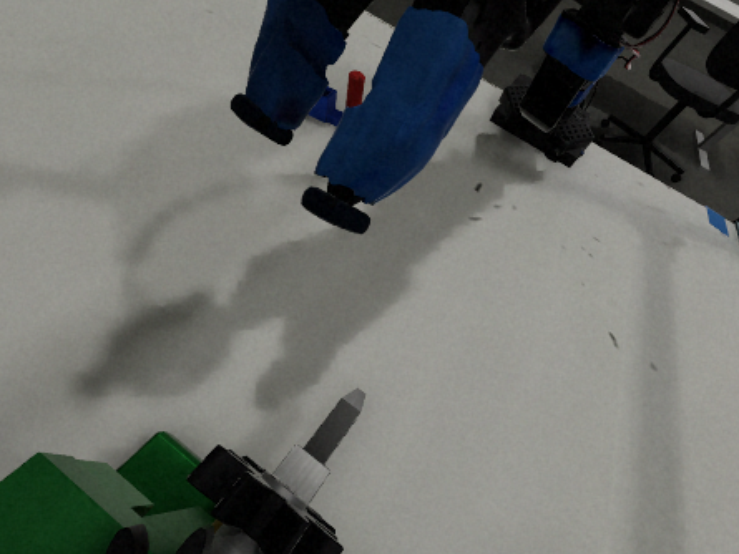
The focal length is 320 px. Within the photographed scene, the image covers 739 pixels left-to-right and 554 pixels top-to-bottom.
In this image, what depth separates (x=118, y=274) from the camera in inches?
7.17

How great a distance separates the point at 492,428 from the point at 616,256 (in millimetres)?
200

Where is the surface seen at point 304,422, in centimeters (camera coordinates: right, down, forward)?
(-2.7, 6.7, 15.6)

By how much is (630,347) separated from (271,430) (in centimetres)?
23.3

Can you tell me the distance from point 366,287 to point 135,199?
0.140 m

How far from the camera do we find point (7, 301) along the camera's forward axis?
0.556 feet

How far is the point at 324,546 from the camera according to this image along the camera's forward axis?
72 mm

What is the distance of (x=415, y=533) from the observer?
13.8cm

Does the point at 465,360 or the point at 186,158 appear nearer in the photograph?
the point at 465,360

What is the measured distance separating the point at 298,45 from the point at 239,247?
0.129 metres

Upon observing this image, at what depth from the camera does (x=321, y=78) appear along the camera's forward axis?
9.8cm

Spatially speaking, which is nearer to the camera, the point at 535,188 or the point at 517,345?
the point at 517,345

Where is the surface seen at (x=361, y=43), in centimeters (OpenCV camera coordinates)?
(-0.3, -26.1, 36.0)

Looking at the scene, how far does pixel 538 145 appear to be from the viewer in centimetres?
31.2

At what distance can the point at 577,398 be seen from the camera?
0.580 ft

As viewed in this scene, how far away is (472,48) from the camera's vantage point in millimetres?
67

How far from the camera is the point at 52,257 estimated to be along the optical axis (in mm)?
182

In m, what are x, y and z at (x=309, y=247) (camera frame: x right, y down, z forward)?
(-0.033, -0.018, 0.207)

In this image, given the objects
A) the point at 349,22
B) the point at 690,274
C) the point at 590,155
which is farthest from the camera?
the point at 590,155

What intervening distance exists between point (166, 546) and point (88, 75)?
12.18 inches

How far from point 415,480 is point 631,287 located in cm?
22.7

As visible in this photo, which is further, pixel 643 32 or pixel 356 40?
pixel 356 40

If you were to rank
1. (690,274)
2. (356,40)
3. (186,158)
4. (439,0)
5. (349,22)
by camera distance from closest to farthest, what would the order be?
1. (439,0)
2. (349,22)
3. (186,158)
4. (690,274)
5. (356,40)
